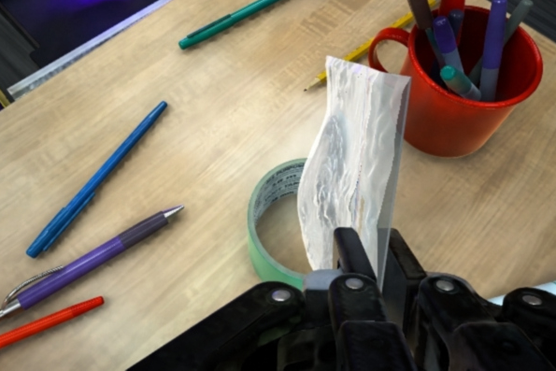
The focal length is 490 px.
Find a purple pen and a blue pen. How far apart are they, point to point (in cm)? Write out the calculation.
Purple pen: pixel (130, 235), depth: about 33.8 cm
Blue pen: pixel (91, 186), depth: about 35.7 cm
Gap in the image plane: about 4.7 cm
Depth gap = 35.7 - 33.8 = 1.9 cm
Total distance = sqrt(gap in the image plane^2 + depth gap^2) = sqrt(4.7^2 + 1.9^2) = 5.1 cm
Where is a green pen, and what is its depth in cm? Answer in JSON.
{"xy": [195, 40], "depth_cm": 42.3}
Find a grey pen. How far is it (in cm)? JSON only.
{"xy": [525, 6], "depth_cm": 32.4}
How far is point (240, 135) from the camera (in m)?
0.389
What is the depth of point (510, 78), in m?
0.363
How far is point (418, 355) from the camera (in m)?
0.122
